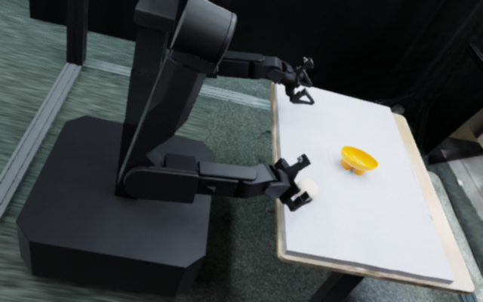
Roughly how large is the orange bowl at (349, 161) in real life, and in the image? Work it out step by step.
Physical size ≈ 11.7 cm
Opposite edges: (341, 153), (374, 169)
Size in the image = √((374 - 341)² + (169 - 153)²) = 37 px
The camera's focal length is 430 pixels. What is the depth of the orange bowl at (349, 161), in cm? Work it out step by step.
Distance from the camera = focal length · physical size / size in the image = 430 · 11.7 / 37 = 136.0 cm
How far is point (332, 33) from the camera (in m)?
2.492
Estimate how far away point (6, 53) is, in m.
2.214
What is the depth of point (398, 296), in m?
1.835
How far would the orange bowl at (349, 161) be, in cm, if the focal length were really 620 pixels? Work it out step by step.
Distance from the camera = focal length · physical size / size in the image = 620 · 11.7 / 37 = 196.1 cm
